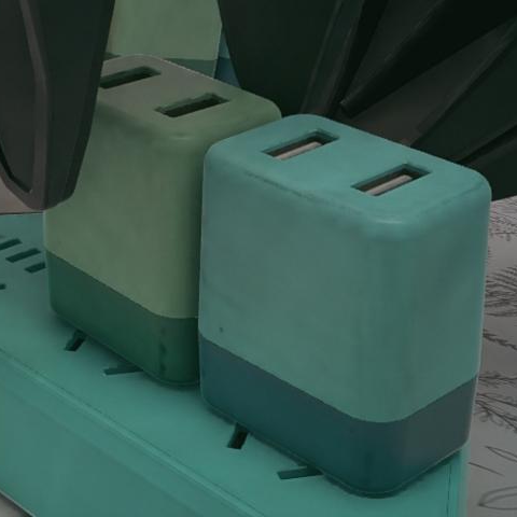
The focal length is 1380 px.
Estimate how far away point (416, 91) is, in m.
0.271
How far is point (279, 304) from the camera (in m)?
0.206
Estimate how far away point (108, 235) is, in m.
0.234
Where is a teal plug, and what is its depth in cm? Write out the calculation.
Location: (391, 311)
Opposite edges: (327, 474), (351, 127)
Apparent size = sqrt((351 - 327)**2 + (474 - 127)**2) = 348 px
Actual size ~ 5.3 cm
Depth = focal length * actual size / apparent size = 1380 * 5.3 / 348 = 21.0 cm
